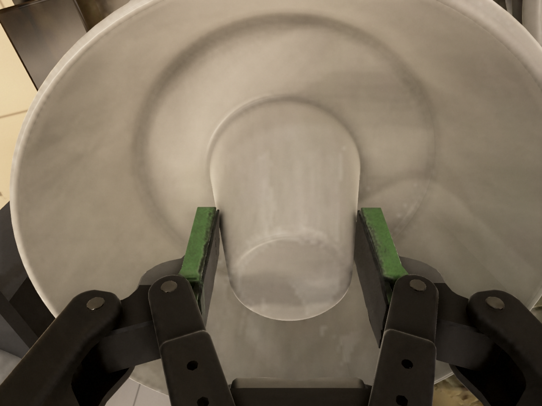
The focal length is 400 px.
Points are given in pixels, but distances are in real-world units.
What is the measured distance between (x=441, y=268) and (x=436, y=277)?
0.066 m

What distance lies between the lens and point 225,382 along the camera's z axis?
0.084m

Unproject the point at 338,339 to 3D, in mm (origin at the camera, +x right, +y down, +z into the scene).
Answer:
(33, 68, 201)

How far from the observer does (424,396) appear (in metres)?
0.081

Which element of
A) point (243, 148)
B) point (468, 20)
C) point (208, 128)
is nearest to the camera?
point (468, 20)

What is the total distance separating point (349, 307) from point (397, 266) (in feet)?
0.304

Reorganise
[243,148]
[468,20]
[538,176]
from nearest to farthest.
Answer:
[468,20] < [538,176] < [243,148]

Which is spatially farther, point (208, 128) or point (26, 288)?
point (26, 288)

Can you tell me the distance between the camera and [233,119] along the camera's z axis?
0.176m

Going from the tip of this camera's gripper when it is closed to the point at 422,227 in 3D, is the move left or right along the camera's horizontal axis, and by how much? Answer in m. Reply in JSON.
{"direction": "right", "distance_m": 0.067}

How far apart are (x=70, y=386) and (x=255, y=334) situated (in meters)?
0.120

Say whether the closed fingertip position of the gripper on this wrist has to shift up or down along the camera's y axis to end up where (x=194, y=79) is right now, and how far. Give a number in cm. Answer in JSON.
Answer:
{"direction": "up", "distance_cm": 6.1}

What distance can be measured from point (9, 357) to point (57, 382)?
0.293m

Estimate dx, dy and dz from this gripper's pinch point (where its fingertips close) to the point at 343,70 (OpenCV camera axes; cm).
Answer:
(2.3, -6.4, 0.6)

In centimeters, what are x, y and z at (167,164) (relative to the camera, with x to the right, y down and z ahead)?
(-4.8, -1.8, 18.9)

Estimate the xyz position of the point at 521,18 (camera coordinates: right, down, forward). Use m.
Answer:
(0.155, -0.114, 0.251)

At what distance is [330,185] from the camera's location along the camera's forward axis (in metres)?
0.141

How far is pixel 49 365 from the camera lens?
9.1 centimetres

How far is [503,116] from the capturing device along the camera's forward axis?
128 mm

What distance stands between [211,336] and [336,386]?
0.388 feet

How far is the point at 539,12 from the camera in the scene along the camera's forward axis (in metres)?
0.228

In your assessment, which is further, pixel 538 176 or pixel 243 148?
pixel 243 148

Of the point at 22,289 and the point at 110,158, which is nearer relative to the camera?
the point at 110,158

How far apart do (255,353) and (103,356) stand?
0.103 metres

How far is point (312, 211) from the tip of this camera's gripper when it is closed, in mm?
34

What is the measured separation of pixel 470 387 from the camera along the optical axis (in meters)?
0.112

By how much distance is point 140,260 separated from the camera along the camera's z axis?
7.45 inches
